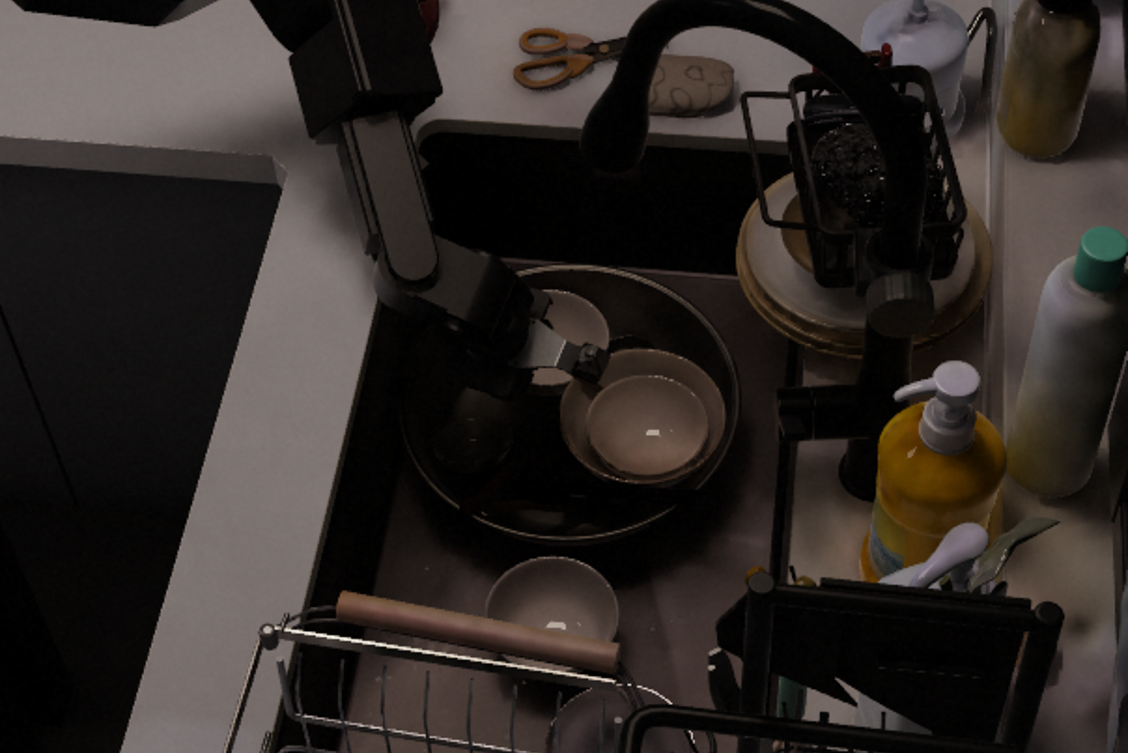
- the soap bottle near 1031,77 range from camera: 5 ft
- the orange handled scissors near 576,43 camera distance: 6 ft
